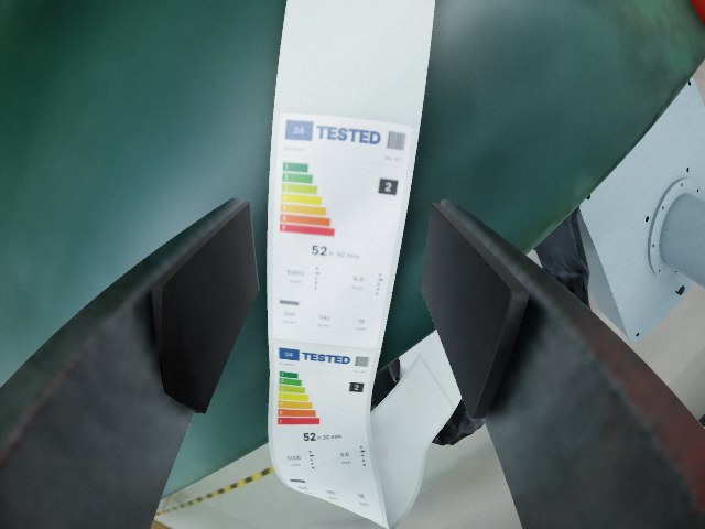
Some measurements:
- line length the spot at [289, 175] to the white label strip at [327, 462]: 5.2 inches
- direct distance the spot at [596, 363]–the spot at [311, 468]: 6.0 inches
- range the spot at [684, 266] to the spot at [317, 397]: 30.3 inches
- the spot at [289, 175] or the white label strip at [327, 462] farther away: the white label strip at [327, 462]
